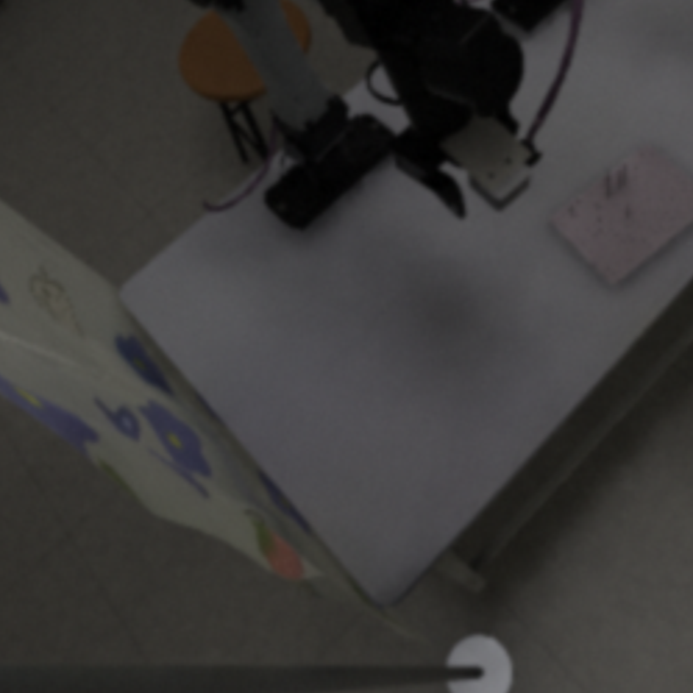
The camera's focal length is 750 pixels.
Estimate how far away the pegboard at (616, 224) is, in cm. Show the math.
Physical size: about 17.8 cm
Edge pixels: (579, 254), (681, 172)
Size in pixels = sqrt((681 - 579)^2 + (254 - 172)^2) = 131 px
Distance from the camera = focal length * physical size / size in pixels = 750 * 17.8 / 131 = 101.9 cm
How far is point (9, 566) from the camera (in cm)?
167.2
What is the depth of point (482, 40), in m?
0.54
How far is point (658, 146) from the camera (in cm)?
102.6
